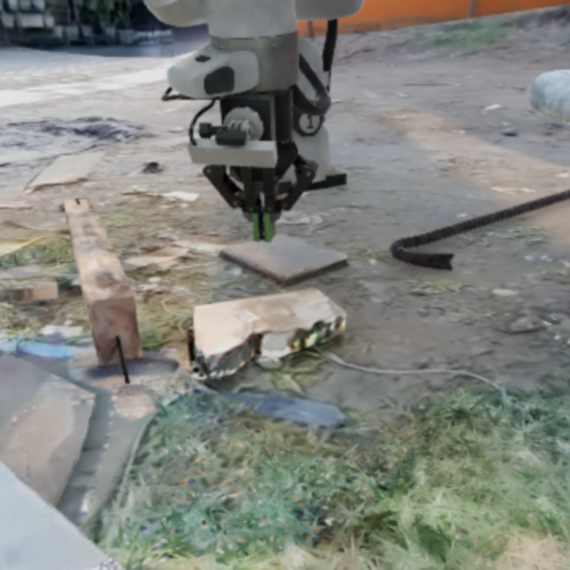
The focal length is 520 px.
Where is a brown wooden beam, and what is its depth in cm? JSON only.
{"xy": [95, 268], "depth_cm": 49.1}
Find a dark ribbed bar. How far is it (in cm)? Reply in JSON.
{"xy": [404, 244], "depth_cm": 68.9}
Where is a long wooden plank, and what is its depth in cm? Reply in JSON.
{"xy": [43, 285], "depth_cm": 55.7}
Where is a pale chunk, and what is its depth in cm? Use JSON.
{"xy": [254, 333], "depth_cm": 44.2}
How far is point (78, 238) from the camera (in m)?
0.577
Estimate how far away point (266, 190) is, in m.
0.590
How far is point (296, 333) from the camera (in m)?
0.450
